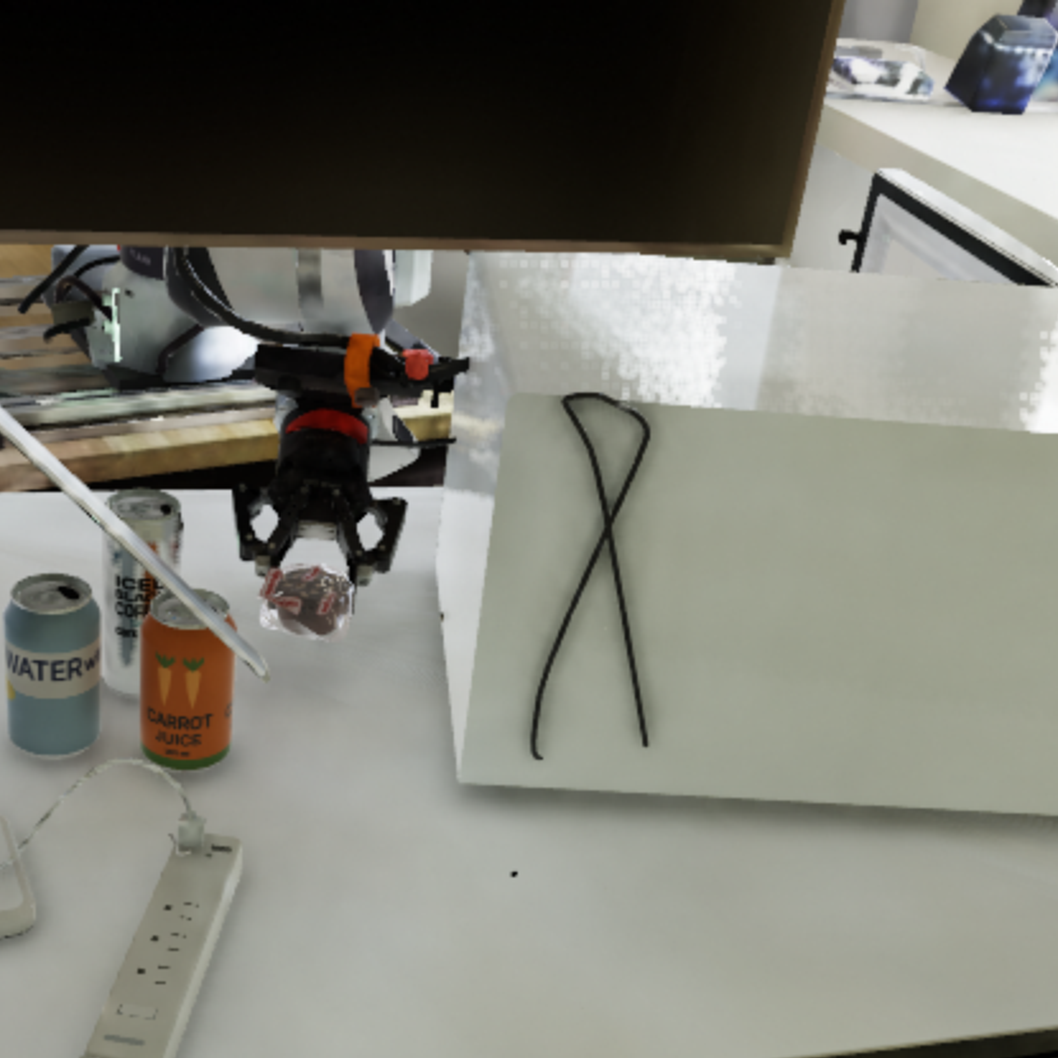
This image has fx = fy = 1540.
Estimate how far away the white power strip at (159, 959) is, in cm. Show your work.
Physical size ≈ 4.7 cm
Edges: (130, 948), (203, 977)
Size in pixels = √((203 − 130)² + (977 − 948)²) = 79 px
Distance = focal length × physical size / size in pixels = 1540 × 4.7 / 79 = 91.6 cm
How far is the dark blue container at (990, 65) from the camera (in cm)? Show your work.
Physical size ≈ 13.9 cm
Edges: (966, 44), (1040, 80)
Size in pixels = √((1040 − 966)² + (80 − 44)²) = 82 px
Distance = focal length × physical size / size in pixels = 1540 × 13.9 / 82 = 261.0 cm
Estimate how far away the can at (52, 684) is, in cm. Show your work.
Physical size ≈ 13.0 cm
Edges: (52, 574), (52, 759)
Size in pixels = 759 − 574 = 185 px
Distance = focal length × physical size / size in pixels = 1540 × 13.0 / 185 = 108.2 cm
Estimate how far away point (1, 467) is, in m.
1.506
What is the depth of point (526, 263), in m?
1.207
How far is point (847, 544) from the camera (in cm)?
101.3
